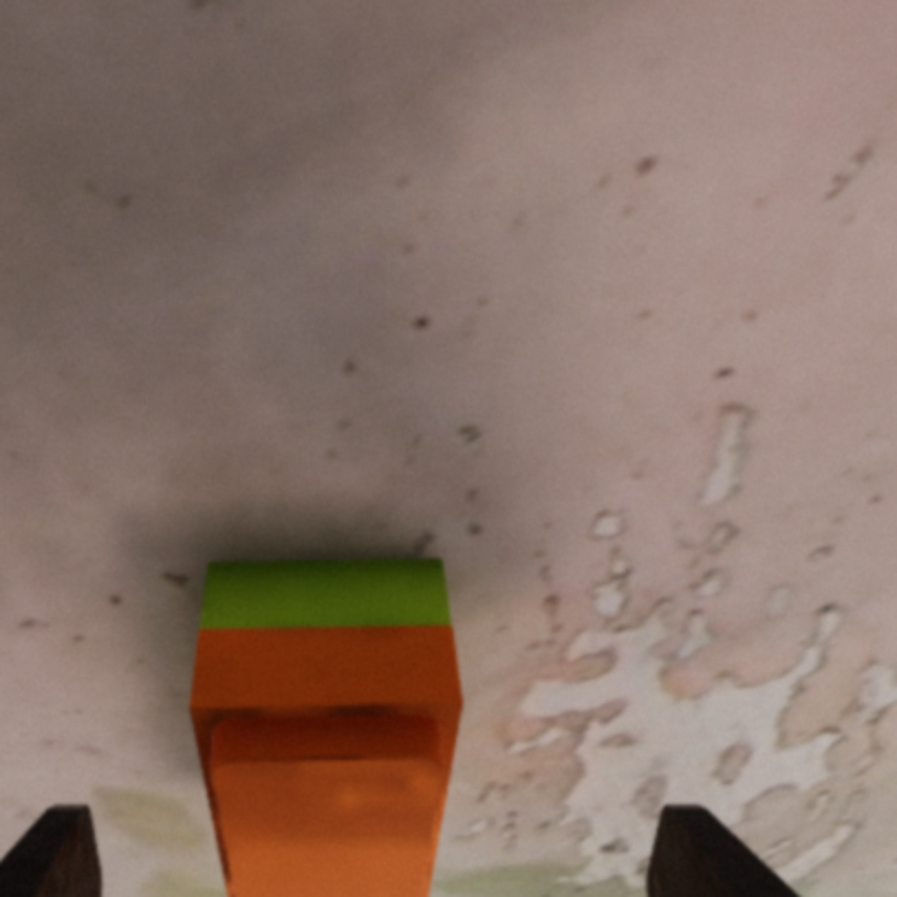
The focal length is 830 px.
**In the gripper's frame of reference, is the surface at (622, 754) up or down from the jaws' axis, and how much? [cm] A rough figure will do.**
Move 3 cm down.

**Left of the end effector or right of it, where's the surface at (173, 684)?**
Left!

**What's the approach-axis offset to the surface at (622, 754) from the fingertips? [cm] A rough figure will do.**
About 4 cm along the axis.

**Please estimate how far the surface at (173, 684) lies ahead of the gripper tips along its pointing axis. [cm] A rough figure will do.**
About 3 cm, forward only.

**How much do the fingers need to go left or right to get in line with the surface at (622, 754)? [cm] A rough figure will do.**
About 4 cm right, I think.

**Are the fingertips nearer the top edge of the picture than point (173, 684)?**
No.

